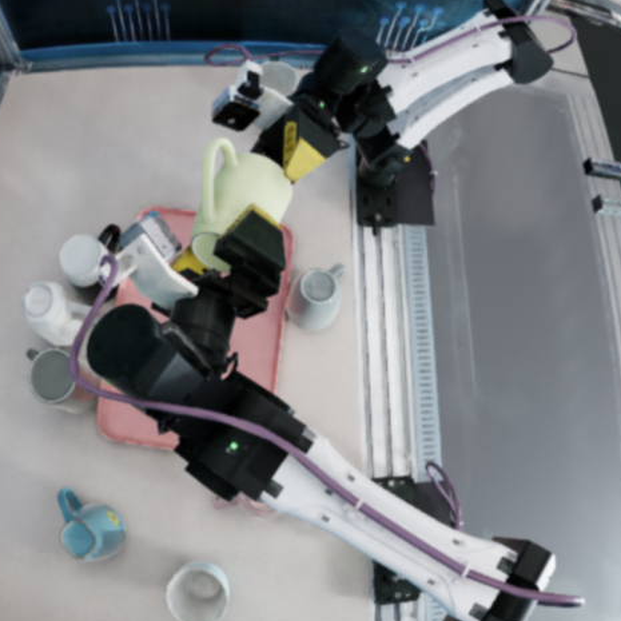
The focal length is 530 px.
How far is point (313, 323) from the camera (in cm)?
78.1
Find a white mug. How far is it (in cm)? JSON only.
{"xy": [56, 301], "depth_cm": 63.7}
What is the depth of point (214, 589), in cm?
67.6
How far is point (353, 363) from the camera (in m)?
0.82
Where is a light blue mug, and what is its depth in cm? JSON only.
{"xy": [196, 604], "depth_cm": 64.9}
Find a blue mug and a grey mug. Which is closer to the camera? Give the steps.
Blue mug: at (102, 533), depth ≈ 59.4 cm
Grey mug: at (311, 307), depth ≈ 73.6 cm
Compare the depths: 59.4 < 73.6
Closer: blue mug
